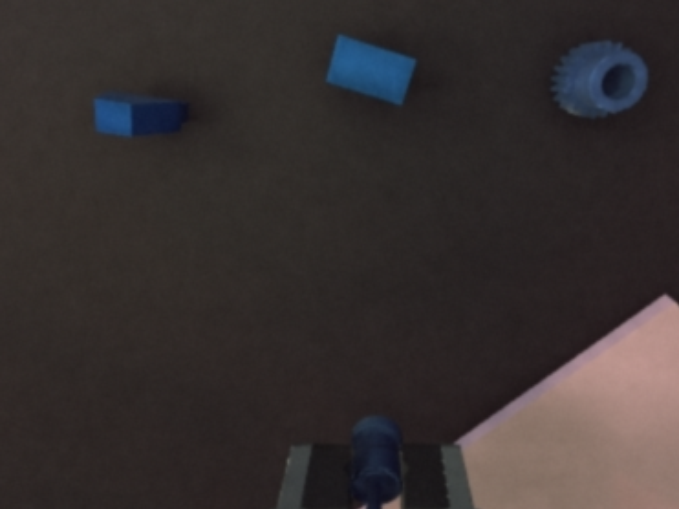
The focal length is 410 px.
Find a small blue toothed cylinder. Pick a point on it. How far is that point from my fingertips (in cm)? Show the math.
Where the fingertips would meet: at (376, 455), depth ≈ 10.5 cm
Small blue toothed cylinder: at (584, 79), depth ≈ 11.6 cm
Forward = object depth - fingertip depth = 11.6 - 10.5 = 1.1 cm
Right of the fingertips ≈ 5.9 cm
Down from the fingertips ≈ -10.0 cm
Distance = sqrt(forward^2 + right^2 + down^2) = sqrt(1.1^2 + 5.9^2 + (-10.0)^2) = 11.7 cm
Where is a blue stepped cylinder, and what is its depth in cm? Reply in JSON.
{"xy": [374, 449], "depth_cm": 10.1}
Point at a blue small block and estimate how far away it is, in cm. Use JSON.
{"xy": [108, 112], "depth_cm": 11.1}
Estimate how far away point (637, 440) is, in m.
0.173
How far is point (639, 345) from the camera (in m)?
0.157
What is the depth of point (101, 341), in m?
0.166
